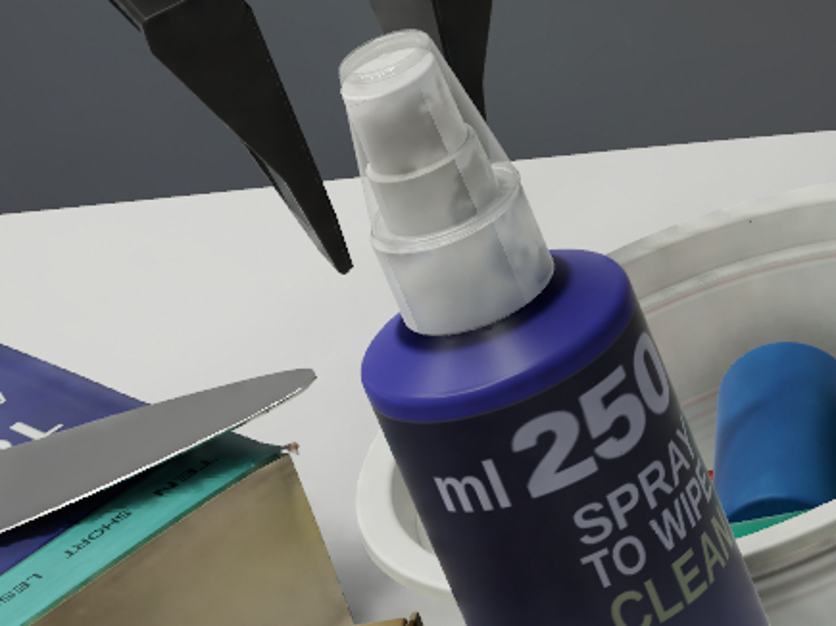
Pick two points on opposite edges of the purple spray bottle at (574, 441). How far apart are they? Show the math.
Real span: about 5.0 cm
Endpoints: (415, 507), (678, 400)
Span in pixels = sqrt((678 - 415)^2 + (507 - 400)^2) = 284 px
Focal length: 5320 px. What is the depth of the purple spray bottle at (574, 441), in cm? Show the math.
Depth = focal length * real span / span in pixels = 5320 * 5.0 / 284 = 93.7 cm
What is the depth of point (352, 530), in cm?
120.4
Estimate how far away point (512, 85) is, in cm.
277.7
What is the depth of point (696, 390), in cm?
113.0
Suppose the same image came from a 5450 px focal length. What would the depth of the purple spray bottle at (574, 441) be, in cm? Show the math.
Depth = focal length * real span / span in pixels = 5450 * 5.0 / 284 = 96.0 cm
